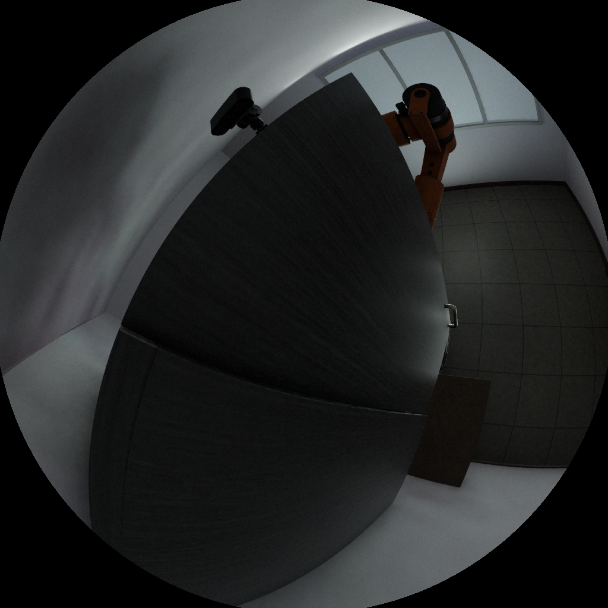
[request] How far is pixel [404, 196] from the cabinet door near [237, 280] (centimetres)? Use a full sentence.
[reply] The distance from pixel [404, 196] to the cabinet door near [237, 280] is 22.4 cm.
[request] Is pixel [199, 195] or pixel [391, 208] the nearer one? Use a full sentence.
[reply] When pixel [199, 195] and pixel [391, 208] are compared by distance to the camera, the closer is pixel [199, 195].
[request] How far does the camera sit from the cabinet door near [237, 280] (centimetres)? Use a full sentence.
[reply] The cabinet door near [237, 280] appears at a camera distance of 8.8 cm.
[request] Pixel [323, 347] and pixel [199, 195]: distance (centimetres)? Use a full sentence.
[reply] A string stretched from pixel [323, 347] to pixel [199, 195] would measure 10.8 cm.
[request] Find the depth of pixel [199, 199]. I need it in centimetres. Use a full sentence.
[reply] Measured from the camera, pixel [199, 199] is 7.1 cm away.
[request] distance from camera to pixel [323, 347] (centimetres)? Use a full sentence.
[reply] The camera is separated from pixel [323, 347] by 13.3 cm.
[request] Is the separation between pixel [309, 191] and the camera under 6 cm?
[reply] No
